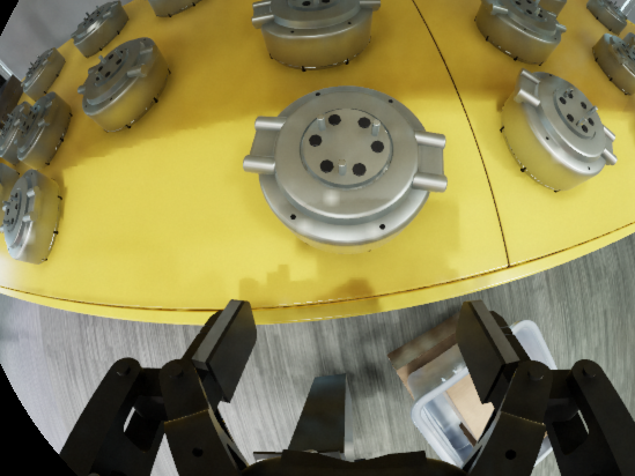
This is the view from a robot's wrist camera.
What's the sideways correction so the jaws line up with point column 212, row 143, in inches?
4.2 inches left
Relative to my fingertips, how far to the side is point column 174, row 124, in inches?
5.9 inches left
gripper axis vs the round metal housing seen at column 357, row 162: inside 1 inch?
No
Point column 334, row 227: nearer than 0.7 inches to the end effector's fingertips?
No
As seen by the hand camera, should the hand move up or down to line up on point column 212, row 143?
Up
